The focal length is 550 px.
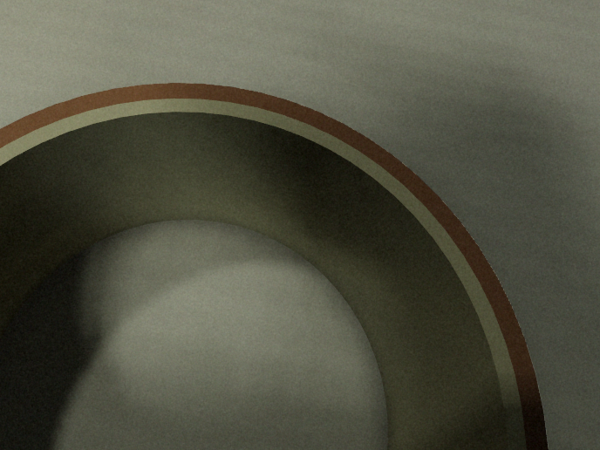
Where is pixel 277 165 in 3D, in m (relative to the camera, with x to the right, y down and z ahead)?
(-0.004, -0.010, 0.087)

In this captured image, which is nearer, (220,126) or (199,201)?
(220,126)

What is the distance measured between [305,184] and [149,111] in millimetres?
28

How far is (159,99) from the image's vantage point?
0.248 ft

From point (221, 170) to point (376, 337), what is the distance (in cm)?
4.5

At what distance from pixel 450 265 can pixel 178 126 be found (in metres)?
0.042

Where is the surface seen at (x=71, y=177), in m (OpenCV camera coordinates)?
(-0.035, -0.007, 0.082)

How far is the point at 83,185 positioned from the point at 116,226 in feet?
0.075

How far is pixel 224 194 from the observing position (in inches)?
4.05

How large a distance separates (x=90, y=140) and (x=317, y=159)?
0.033m

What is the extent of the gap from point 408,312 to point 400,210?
2.2 cm

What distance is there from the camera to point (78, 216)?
0.095 meters

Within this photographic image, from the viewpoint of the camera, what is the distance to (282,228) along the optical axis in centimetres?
11.0

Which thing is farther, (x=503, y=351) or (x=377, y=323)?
(x=377, y=323)

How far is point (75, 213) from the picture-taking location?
0.094m

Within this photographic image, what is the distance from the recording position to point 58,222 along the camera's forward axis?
9.2cm

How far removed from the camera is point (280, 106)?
79mm

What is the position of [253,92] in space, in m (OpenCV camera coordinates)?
(-0.007, -0.019, 0.079)

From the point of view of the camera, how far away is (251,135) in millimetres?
81

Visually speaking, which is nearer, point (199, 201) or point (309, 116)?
point (309, 116)

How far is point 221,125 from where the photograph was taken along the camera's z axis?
7.9cm
